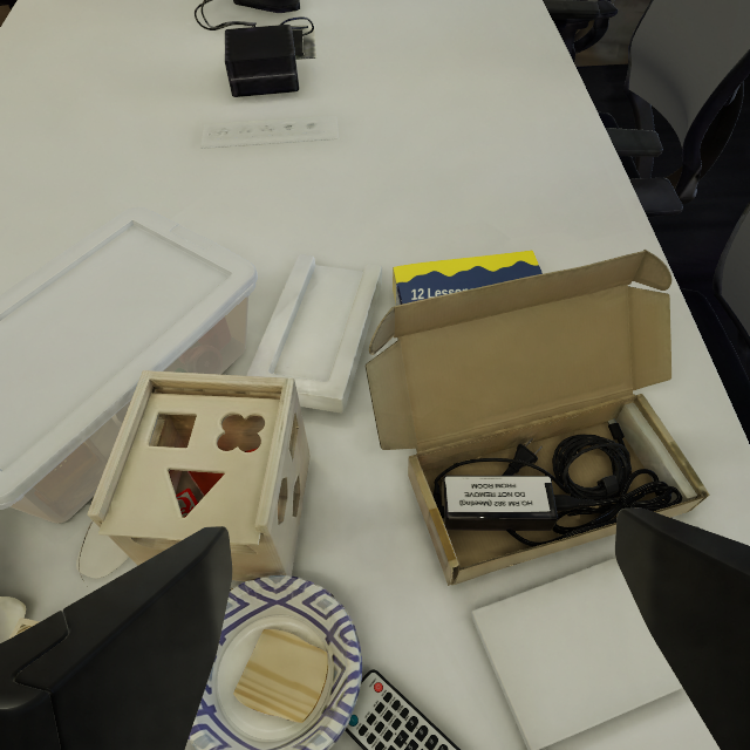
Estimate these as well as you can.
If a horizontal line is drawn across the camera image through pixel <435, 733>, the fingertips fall above it.
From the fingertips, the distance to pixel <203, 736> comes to 17.5 inches.
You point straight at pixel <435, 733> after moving 1.8 inches to the right and 13.0 inches down.
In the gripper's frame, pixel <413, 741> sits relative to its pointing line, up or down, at 13.1 inches down.
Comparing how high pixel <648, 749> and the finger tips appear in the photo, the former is lower.
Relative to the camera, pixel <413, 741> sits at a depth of 18.2 inches.
